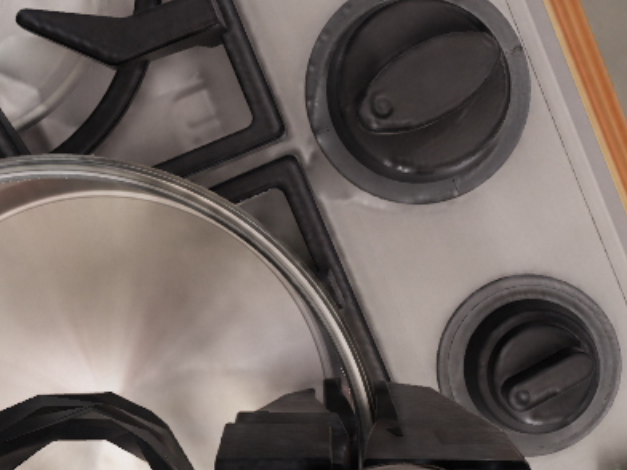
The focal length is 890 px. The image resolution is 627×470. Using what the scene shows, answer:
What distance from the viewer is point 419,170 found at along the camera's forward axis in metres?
0.224

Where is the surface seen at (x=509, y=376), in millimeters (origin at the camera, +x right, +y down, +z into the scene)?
(49, 36, 223)

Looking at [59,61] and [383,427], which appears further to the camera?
[59,61]

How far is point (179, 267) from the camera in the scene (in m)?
0.163

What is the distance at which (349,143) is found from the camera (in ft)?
0.746

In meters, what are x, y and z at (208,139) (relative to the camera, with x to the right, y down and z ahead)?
(-0.028, -0.025, 0.234)

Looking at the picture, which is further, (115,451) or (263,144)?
(263,144)

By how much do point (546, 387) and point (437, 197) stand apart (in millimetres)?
56

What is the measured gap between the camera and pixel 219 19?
8.48 inches

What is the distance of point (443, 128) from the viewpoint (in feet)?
0.731

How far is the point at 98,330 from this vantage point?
164mm

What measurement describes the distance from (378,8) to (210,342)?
0.103m

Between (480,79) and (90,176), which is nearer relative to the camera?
(90,176)

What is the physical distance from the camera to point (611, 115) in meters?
0.247

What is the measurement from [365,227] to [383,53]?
1.79 inches

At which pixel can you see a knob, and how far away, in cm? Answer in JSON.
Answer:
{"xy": [413, 114], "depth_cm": 21.3}

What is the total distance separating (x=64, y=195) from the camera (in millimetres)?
161

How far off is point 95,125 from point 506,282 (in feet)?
0.371
